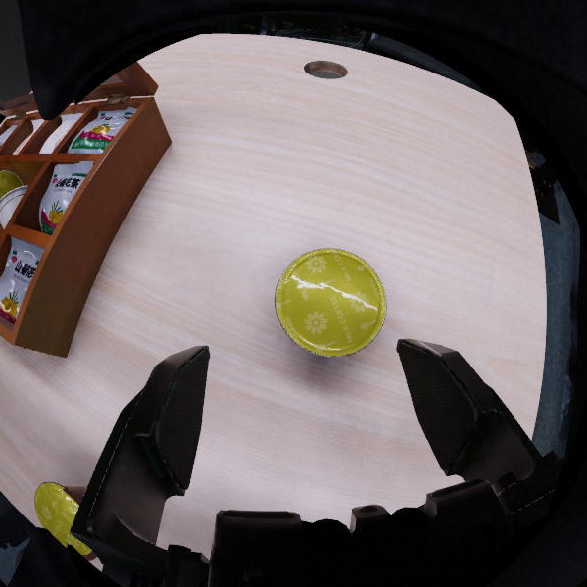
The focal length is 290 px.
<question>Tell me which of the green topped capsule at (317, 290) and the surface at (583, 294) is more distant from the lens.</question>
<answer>surface at (583, 294)</answer>
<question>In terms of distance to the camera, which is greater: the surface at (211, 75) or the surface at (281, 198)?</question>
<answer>surface at (211, 75)</answer>
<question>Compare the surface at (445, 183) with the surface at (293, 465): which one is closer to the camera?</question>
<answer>surface at (293, 465)</answer>
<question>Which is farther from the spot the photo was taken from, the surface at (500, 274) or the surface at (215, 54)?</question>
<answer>surface at (215, 54)</answer>
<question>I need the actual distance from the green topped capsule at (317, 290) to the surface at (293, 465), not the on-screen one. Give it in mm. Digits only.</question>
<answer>97</answer>
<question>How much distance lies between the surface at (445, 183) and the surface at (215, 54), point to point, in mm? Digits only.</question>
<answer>315</answer>
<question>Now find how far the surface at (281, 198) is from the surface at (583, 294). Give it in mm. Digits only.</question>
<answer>1173</answer>
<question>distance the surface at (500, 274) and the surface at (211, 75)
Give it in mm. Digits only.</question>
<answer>342</answer>
